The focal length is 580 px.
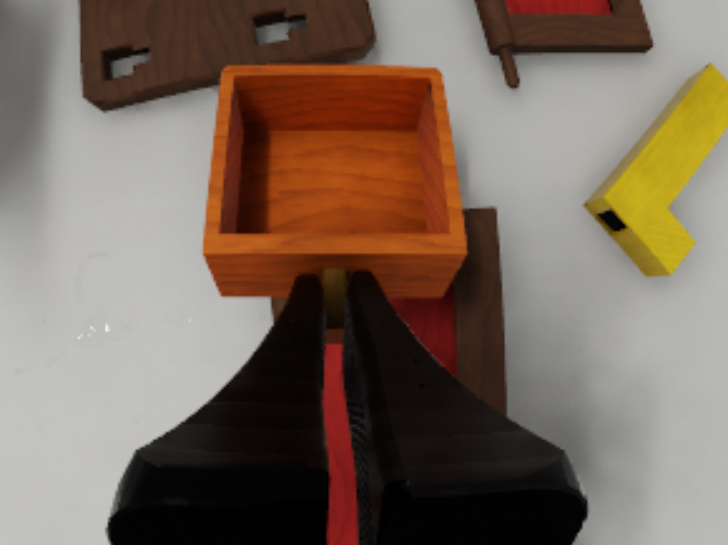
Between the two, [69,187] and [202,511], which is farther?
[69,187]

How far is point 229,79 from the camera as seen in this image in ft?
0.424

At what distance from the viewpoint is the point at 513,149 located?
0.641 ft

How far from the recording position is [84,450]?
18.6cm

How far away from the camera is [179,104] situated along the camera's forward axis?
0.633ft

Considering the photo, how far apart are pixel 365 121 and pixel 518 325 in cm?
8.9

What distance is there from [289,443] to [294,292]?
5.0 centimetres

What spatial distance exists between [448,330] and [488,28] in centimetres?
10.6

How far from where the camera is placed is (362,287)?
111 mm

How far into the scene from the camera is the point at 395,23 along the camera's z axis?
0.196 m

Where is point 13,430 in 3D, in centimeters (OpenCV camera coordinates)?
(-13.2, 6.0, 18.6)

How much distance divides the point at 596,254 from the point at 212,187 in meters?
0.138

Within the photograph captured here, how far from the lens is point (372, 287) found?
11.1 cm

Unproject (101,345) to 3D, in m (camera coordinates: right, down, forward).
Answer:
(-0.092, 0.026, 0.188)

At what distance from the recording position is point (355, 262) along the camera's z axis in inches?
4.65

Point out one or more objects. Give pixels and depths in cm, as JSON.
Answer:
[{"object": "drawer", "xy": [315, 134], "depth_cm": 15.1}]

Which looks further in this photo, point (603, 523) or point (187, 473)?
point (603, 523)
